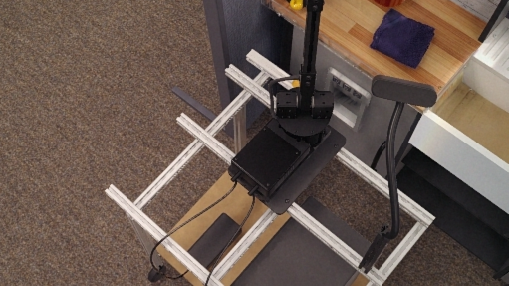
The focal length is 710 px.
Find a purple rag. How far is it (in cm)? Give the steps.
Location: (403, 46)
Opposite edges: (378, 25), (427, 50)
Size in the image = √((427 - 378)² + (50 - 25)²) = 55 px
Physical size ≈ 10.8 cm
Distance = focal length × physical size / size in the image = 710 × 10.8 / 55 = 139.4 cm
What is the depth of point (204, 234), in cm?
161.7
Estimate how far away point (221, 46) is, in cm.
152.3
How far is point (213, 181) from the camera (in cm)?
189.2
